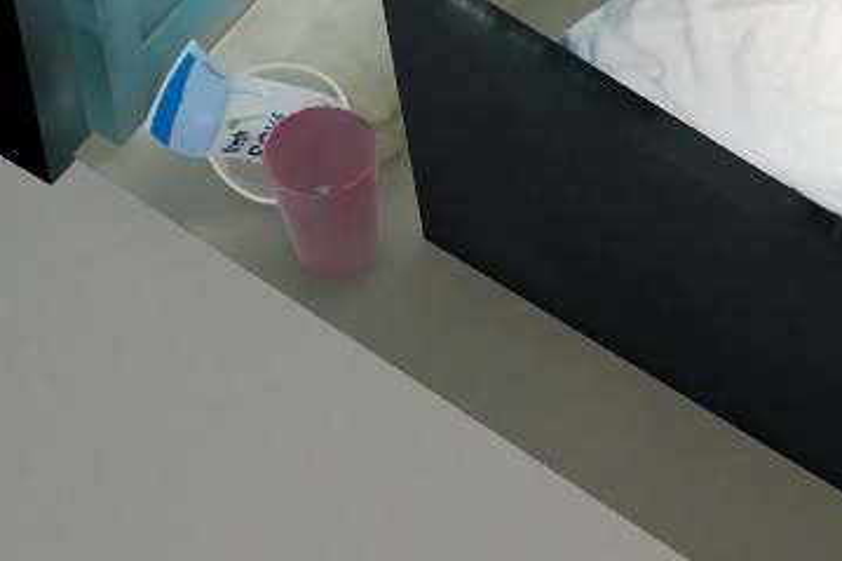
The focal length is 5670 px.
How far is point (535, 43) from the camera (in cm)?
437.0
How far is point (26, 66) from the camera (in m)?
4.64
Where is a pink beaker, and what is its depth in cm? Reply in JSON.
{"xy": [345, 165], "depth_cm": 468.1}
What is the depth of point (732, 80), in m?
4.47
